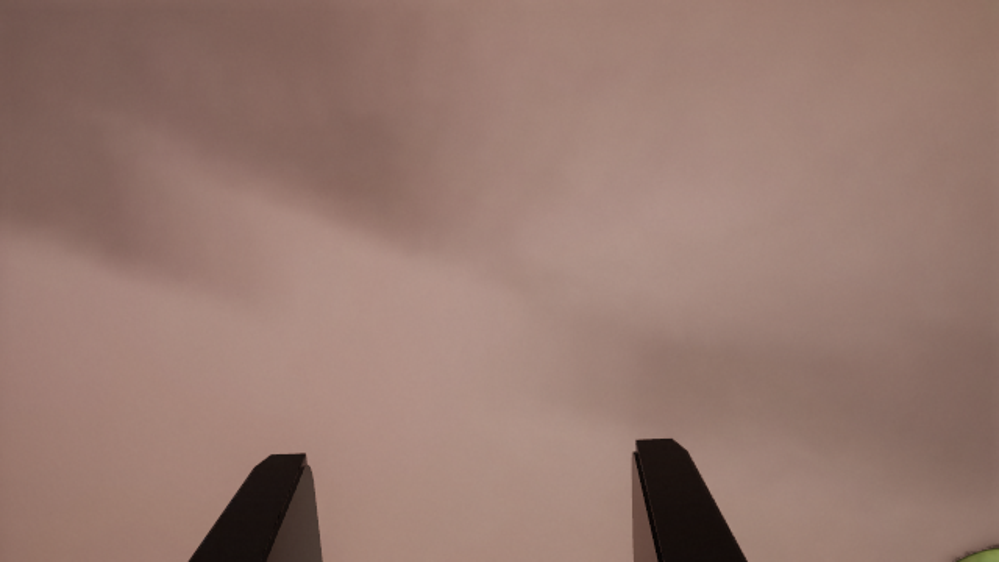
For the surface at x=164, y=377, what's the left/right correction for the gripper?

6.7 cm left

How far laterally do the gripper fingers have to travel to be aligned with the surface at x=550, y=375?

1.3 cm right

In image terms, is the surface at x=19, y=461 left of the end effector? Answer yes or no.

yes

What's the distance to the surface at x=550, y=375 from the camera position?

23.3 cm

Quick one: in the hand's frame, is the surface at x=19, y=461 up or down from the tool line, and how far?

2.4 cm down

